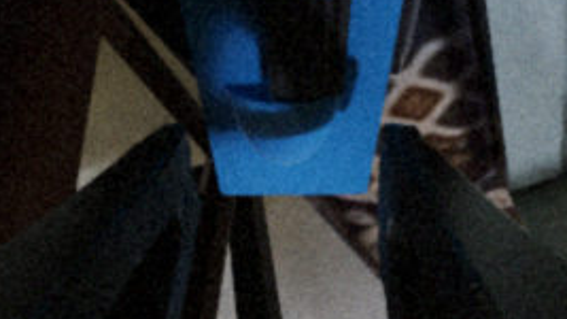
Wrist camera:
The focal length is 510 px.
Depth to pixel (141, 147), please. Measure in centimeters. I'd estimate 7.0 cm.
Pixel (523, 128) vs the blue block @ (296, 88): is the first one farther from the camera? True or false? True.
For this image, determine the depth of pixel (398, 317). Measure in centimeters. Its depth is about 7.0 cm.
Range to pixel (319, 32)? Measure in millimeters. 74 mm from the camera.
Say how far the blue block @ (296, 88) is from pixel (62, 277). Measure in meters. ~0.050 m
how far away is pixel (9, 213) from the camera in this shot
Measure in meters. I'd estimate 0.298 m.
